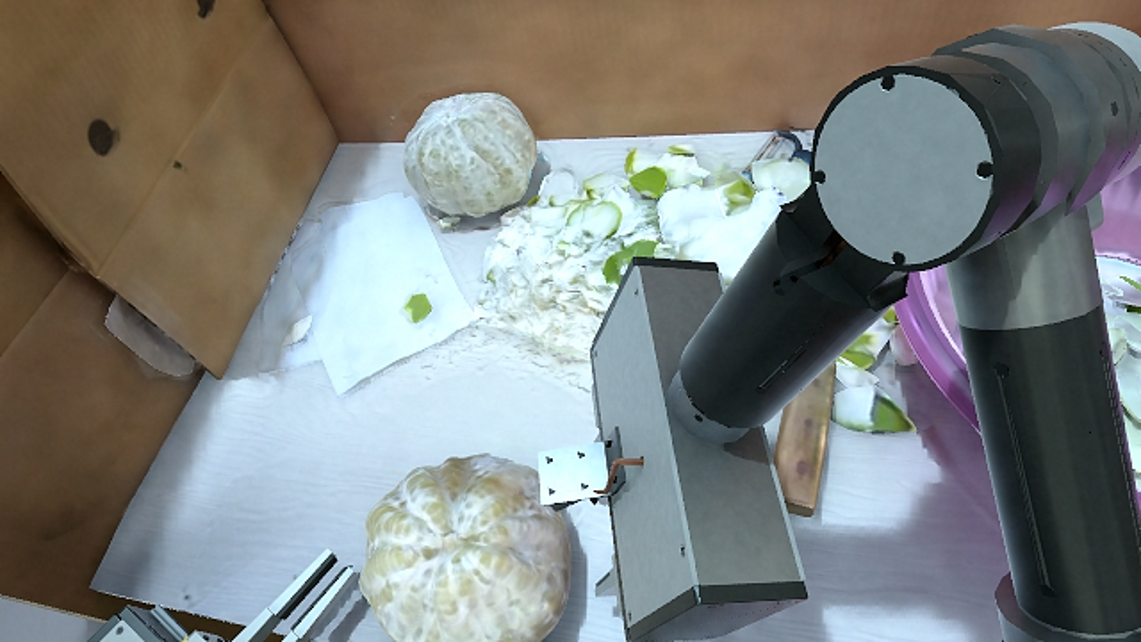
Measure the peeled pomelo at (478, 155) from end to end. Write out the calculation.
Physical size: about 12.0 cm
Opposite edges: (402, 155), (536, 155)
Apparent size = 536 - 402 = 134 px
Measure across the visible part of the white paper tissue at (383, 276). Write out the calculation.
Physical size: about 13.2 cm
Opposite edges: (308, 315), (440, 248)
Apparent size = sqrt((440 - 308)^2 + (315 - 248)^2) = 148 px
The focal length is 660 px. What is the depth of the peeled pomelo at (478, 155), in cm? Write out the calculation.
Depth = focal length * physical size / apparent size = 660 * 12.0 / 134 = 59.1 cm
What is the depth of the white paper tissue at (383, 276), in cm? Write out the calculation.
Depth = focal length * physical size / apparent size = 660 * 13.2 / 148 = 58.9 cm
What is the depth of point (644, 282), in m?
0.30
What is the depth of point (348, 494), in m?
0.49
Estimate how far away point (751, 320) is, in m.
0.20
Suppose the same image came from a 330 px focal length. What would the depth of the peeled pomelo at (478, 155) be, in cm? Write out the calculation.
Depth = focal length * physical size / apparent size = 330 * 12.0 / 134 = 29.6 cm
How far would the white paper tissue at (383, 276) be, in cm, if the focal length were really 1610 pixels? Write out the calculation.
Depth = focal length * physical size / apparent size = 1610 * 13.2 / 148 = 143.6 cm
